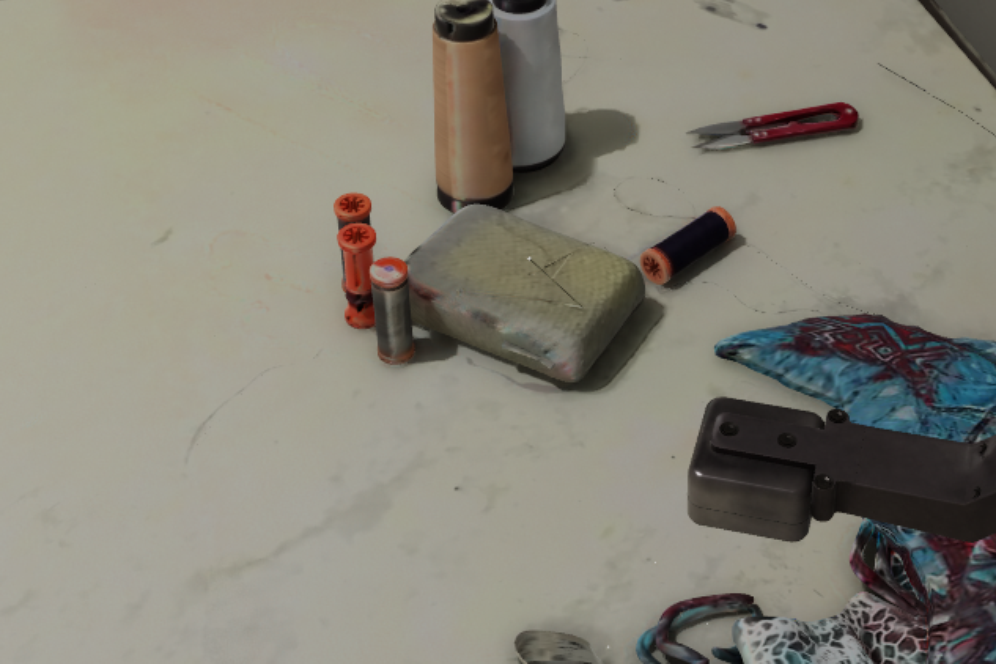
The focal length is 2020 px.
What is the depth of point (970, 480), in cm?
66.4
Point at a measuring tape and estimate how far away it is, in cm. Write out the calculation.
Position in the image: (531, 647)
Edges: (514, 646), (589, 646)
Apparent size = 589 − 514 = 75 px
Physical size ≈ 3.3 cm
Depth = focal length × physical size / apparent size = 2020 × 3.3 / 75 = 88.9 cm
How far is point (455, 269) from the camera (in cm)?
106.3
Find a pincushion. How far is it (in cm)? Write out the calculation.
Position in the image: (498, 293)
Edges: (416, 248), (620, 330)
Apparent size = √((620 − 416)² + (330 − 248)²) = 220 px
Physical size ≈ 11.9 cm
Depth = focal length × physical size / apparent size = 2020 × 11.9 / 220 = 109.3 cm
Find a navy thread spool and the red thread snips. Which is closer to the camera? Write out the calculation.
Navy thread spool: pixel (682, 250), depth ≈ 109.9 cm
Red thread snips: pixel (771, 126), depth ≈ 121.1 cm
Compare the depths: 109.9 < 121.1
Answer: navy thread spool
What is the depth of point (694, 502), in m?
0.68
